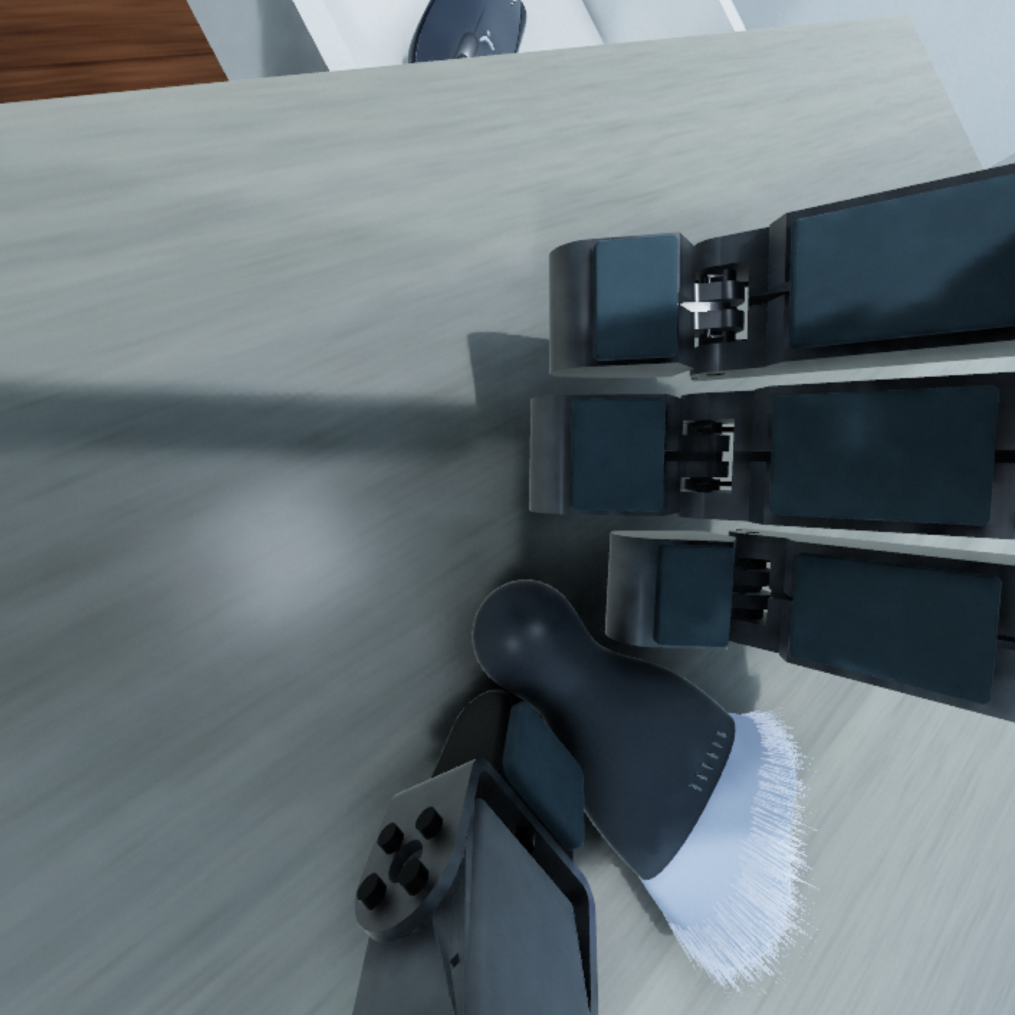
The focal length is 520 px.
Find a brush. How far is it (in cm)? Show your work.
Position in the image: (699, 813)
Endpoints: (588, 817), (734, 713)
Size in pixels = √((734 - 588)² + (817 - 713)²) = 179 px
Actual size ≈ 4.3 cm
Depth = focal length · actual size / size in pixels = 520 · 4.3 / 179 = 12.5 cm
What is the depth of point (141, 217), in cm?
11.0
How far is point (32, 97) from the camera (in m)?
0.780
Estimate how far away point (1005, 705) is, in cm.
8.9
